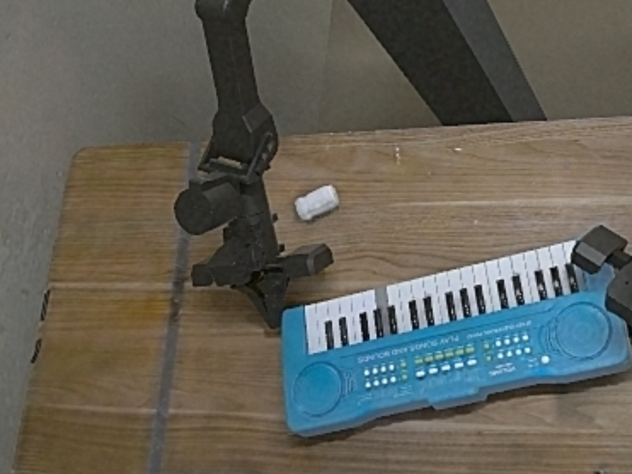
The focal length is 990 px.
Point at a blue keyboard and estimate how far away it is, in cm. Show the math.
Location: (494, 335)
Opposite edges: (436, 274), (462, 403)
Span in the image = sqrt((462 - 436)^2 + (403 - 274)^2) = 132 px
Physical span: about 16.3 cm
Depth = focal length * physical span / span in the image = 990 * 16.3 / 132 = 122.2 cm
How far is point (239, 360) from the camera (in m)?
1.32
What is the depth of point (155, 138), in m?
1.76
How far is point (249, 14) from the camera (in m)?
2.11
